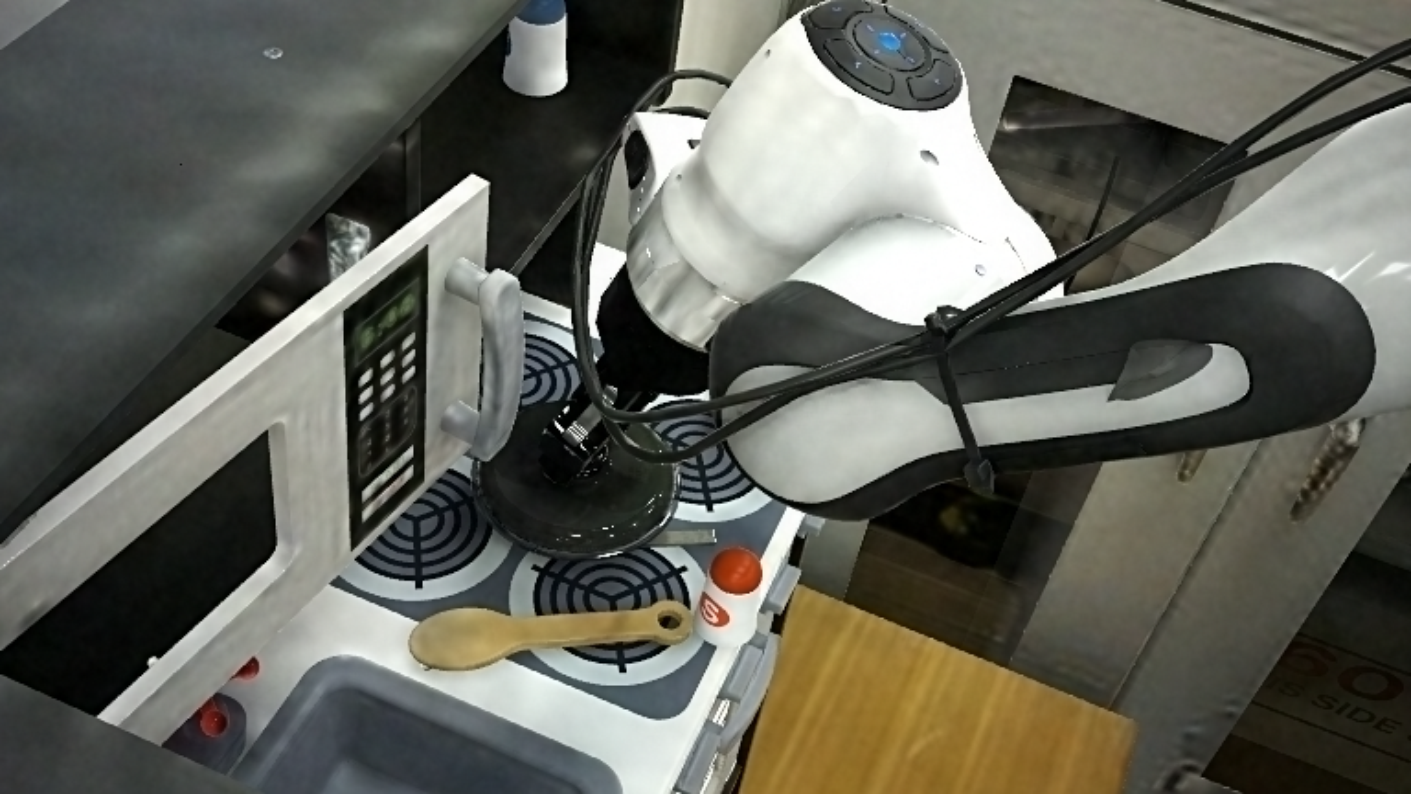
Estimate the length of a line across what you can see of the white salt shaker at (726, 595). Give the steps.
Real span ~ 3.2 cm
Opposite edges: (703, 588), (758, 606)
Span in pixels = sqrt((758 - 703)**2 + (606 - 588)**2) = 58 px
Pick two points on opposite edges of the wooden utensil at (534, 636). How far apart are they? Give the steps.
Real span ~ 15.8 cm
Opposite edges: (408, 641), (692, 631)
Span in pixels = sqrt((692 - 408)**2 + (641 - 631)**2) = 284 px
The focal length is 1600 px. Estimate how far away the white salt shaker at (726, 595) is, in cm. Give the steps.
Distance from the camera = focal length * real span / span in pixels = 1600 * 3.2 / 58 = 88.3 cm
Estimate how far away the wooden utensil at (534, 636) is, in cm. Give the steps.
Distance from the camera = focal length * real span / span in pixels = 1600 * 15.8 / 284 = 89.0 cm
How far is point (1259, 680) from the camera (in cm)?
161.8
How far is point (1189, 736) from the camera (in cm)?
170.9
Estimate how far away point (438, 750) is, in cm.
86.4
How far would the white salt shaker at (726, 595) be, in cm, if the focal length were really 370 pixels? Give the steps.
Distance from the camera = focal length * real span / span in pixels = 370 * 3.2 / 58 = 20.4 cm
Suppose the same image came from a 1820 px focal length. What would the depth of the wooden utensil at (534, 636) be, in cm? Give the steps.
Distance from the camera = focal length * real span / span in pixels = 1820 * 15.8 / 284 = 101.3 cm
